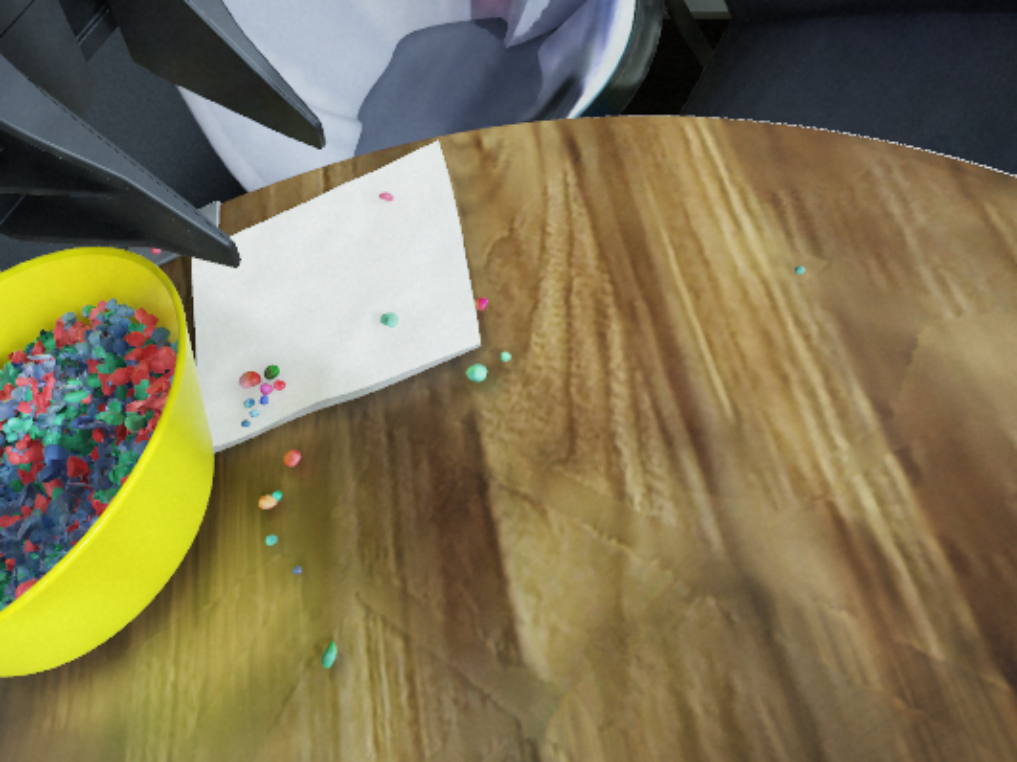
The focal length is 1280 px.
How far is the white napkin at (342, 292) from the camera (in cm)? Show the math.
Real size ≈ 12.0 cm
Endpoints: (197, 355), (463, 241)
Size in pixels = √((463 − 197)² + (355 − 241)²) = 289 px
Distance from the camera = focal length × real size / size in pixels = 1280 × 12.0 / 289 = 53.1 cm
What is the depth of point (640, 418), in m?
0.412
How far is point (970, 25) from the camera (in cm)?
145.7
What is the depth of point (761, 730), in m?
0.331
